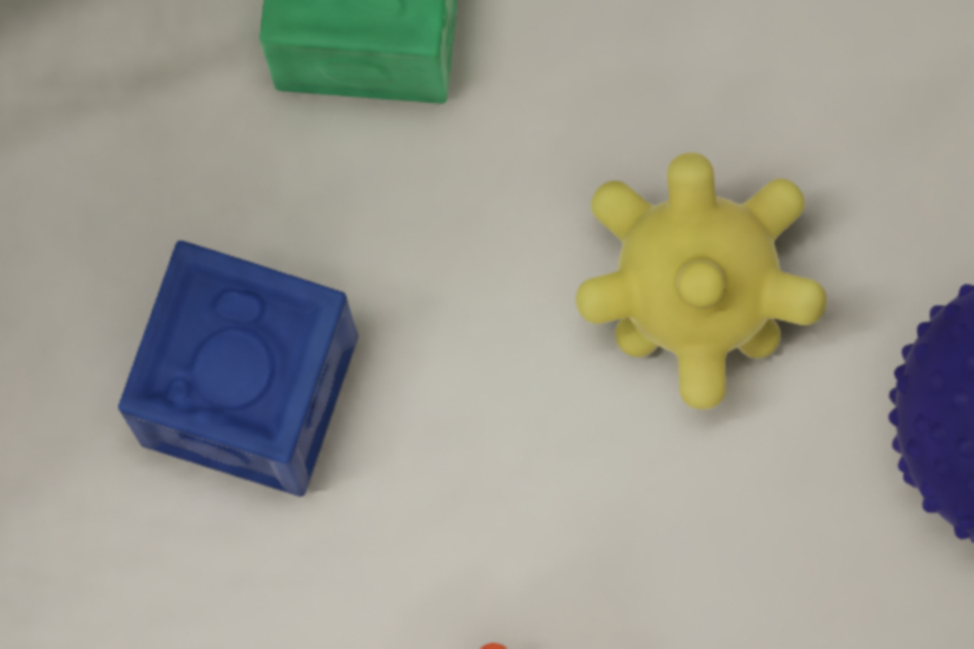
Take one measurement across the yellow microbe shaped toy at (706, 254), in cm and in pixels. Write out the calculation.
Actual size: about 7.1 cm
Edges: (615, 332), (792, 182)
Apparent size = sqrt((792 - 615)^2 + (332 - 182)^2) = 232 px
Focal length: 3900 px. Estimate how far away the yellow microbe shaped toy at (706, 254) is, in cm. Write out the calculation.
Distance from the camera = focal length * actual size / apparent size = 3900 * 7.1 / 232 = 119.4 cm
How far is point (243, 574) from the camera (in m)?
1.18
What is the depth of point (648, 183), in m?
1.20
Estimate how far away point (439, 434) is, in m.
1.19
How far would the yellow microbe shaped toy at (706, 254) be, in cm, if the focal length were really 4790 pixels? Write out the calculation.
Distance from the camera = focal length * actual size / apparent size = 4790 * 7.1 / 232 = 146.6 cm
